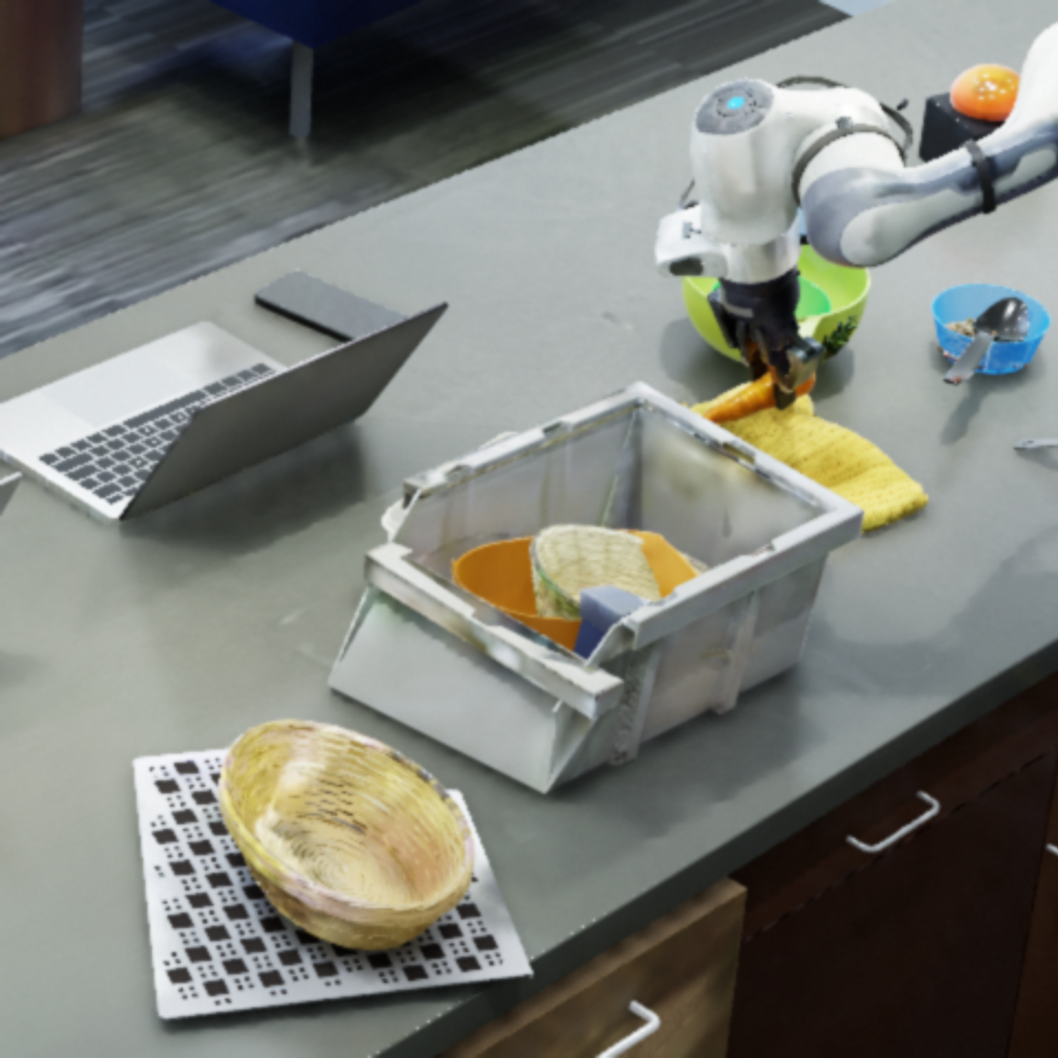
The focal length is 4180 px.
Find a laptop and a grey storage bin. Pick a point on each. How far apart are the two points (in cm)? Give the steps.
Laptop: pixel (173, 386), depth ≈ 391.6 cm
Grey storage bin: pixel (754, 523), depth ≈ 364.1 cm
Gap in the image plane ≈ 56.6 cm
Depth gap = 391.6 - 364.1 = 27.5 cm
Straight-line distance = √(gap in the image plane² + depth gap²) = √(56.6² + 27.5²) = 62.9 cm
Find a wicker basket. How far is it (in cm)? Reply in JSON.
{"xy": [329, 816], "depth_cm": 335.0}
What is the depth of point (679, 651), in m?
3.49
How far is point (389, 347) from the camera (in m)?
3.77
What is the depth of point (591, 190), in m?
4.37
